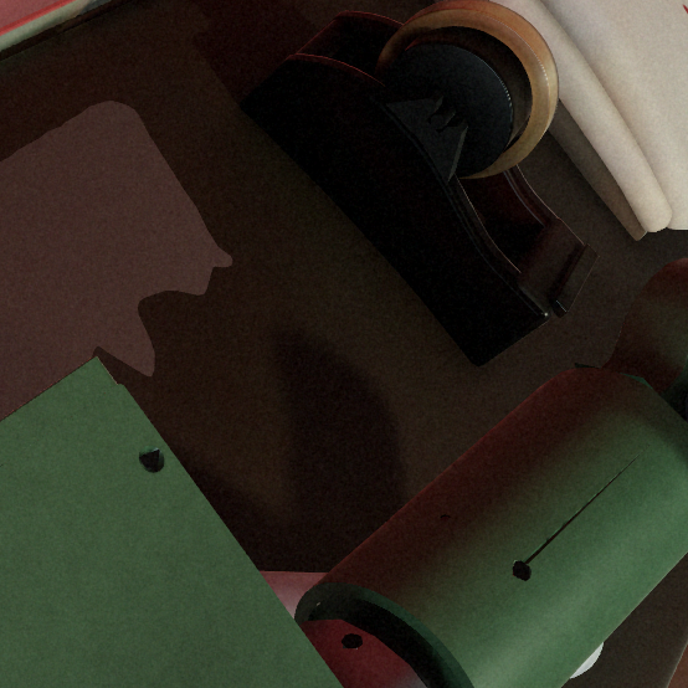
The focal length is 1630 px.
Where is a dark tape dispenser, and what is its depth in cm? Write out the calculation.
Position in the image: (473, 260)
Edges: (303, 46), (549, 317)
Span in the image = √((549 − 303)² + (317 − 46)²) = 366 px
True span ≈ 19.0 cm
Depth = focal length × true span ÷ span in the image = 1630 × 19.0 ÷ 366 = 84.6 cm
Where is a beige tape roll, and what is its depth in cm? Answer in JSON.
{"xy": [514, 25], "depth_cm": 82.1}
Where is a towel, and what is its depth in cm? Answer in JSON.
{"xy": [638, 174], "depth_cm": 105.4}
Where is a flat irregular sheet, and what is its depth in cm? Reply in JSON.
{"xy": [73, 266], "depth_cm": 70.5}
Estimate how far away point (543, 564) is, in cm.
28.9
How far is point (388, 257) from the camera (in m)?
0.86
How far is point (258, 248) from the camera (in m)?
0.80
